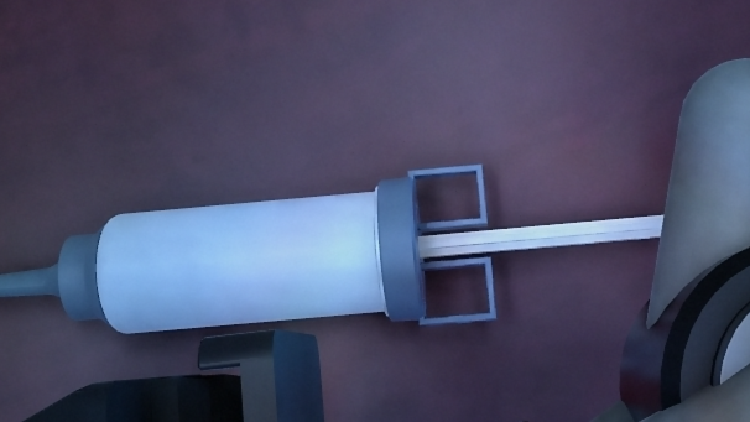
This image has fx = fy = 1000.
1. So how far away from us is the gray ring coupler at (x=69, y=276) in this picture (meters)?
0.351 metres
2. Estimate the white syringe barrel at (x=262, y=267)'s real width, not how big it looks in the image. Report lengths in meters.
0.042 metres
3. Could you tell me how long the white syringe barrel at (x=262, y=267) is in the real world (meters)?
0.098 metres
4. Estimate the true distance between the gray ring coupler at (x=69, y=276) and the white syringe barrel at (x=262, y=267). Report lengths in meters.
0.070 metres
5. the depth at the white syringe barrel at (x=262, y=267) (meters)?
0.343 metres
